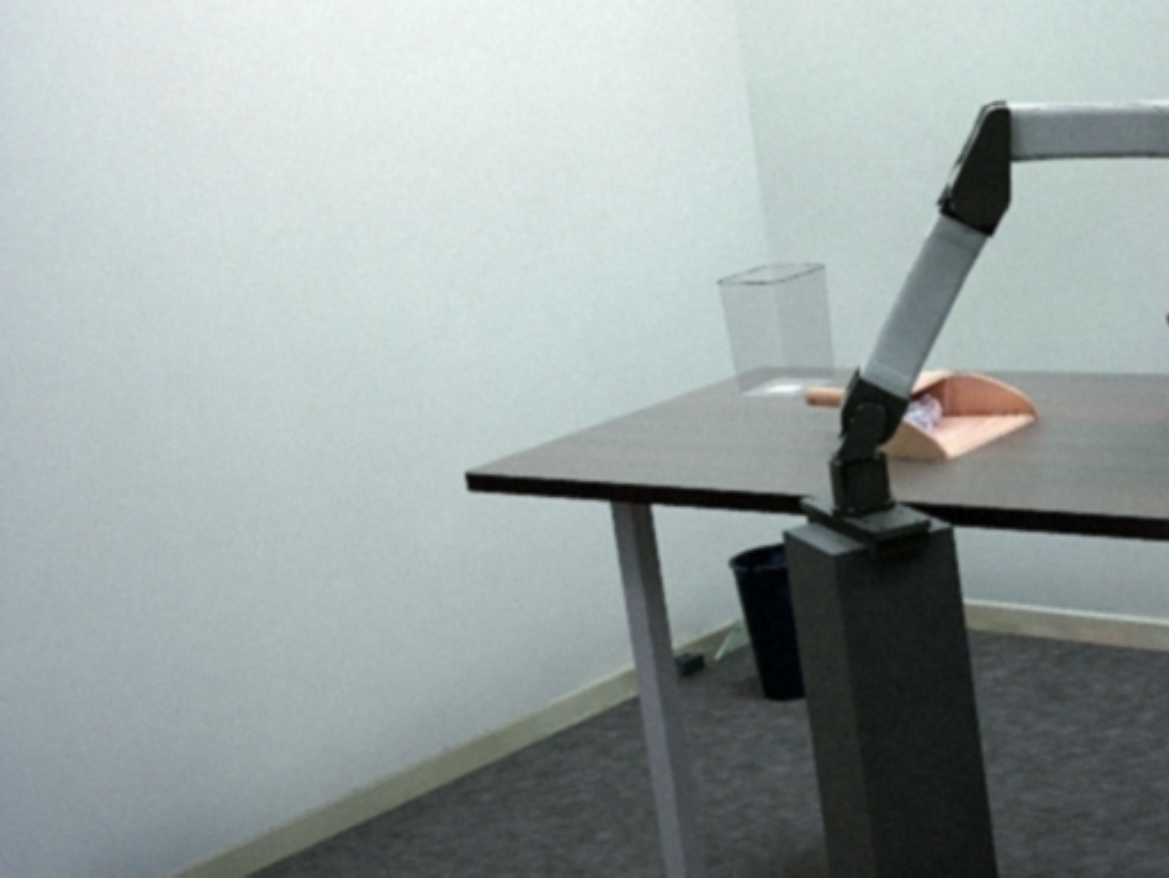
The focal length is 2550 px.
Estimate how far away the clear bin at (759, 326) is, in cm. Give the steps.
True size ≈ 13.9 cm
Opposite edges: (729, 337), (829, 327)
Size in the image = √((829 − 729)² + (337 − 327)²) = 100 px
Depth = focal length × true size ÷ size in the image = 2550 × 13.9 ÷ 100 = 354.4 cm
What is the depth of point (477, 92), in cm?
434.8
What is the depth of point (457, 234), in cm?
431.9
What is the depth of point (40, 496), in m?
3.74
